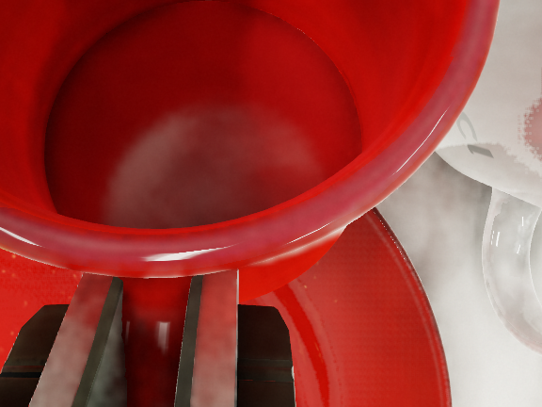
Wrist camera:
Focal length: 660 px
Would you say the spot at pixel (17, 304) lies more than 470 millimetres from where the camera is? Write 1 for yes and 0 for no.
0
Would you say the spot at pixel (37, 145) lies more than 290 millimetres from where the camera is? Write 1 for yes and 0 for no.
0
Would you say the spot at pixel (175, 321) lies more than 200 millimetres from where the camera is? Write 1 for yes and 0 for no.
0
